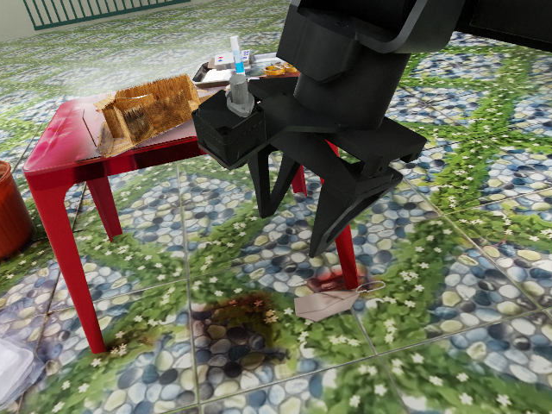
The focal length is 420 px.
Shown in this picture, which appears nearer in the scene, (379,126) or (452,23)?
(452,23)

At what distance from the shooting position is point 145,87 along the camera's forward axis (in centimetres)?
92.9

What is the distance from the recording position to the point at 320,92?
235 mm

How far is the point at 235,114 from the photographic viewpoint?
18.8 centimetres

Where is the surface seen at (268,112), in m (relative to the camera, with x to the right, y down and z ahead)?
(-0.004, -0.049, 0.220)

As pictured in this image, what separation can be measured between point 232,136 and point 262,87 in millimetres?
88

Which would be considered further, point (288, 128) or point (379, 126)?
point (379, 126)

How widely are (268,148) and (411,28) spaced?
0.117 metres

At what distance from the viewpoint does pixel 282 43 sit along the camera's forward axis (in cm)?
24.4

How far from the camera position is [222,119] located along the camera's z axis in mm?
186

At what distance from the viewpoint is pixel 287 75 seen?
1023 millimetres

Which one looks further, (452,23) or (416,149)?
(416,149)

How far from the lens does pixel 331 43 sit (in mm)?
215

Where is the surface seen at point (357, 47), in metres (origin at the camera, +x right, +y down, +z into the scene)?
(0.041, -0.080, 0.214)

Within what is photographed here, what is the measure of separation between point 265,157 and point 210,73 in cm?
95.1

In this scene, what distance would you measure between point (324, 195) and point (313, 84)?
0.207ft

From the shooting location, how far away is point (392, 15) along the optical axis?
0.676 ft
